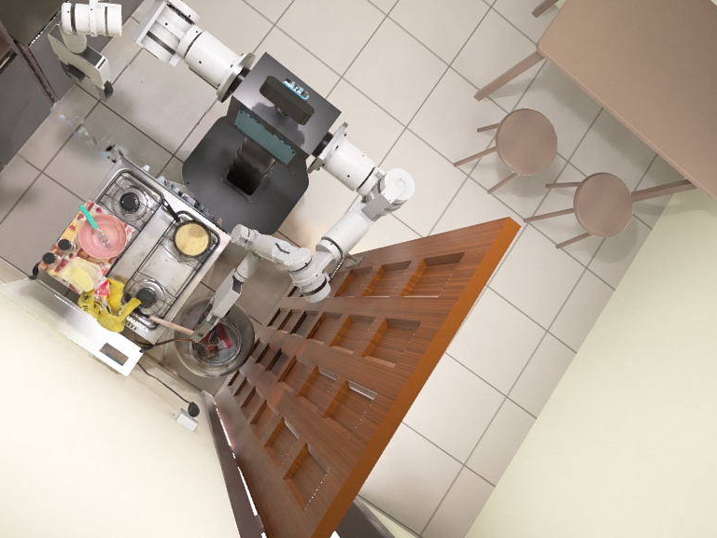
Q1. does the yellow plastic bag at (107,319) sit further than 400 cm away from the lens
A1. nope

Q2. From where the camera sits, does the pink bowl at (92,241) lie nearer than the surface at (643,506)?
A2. yep

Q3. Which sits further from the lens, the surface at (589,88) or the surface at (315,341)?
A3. the surface at (589,88)

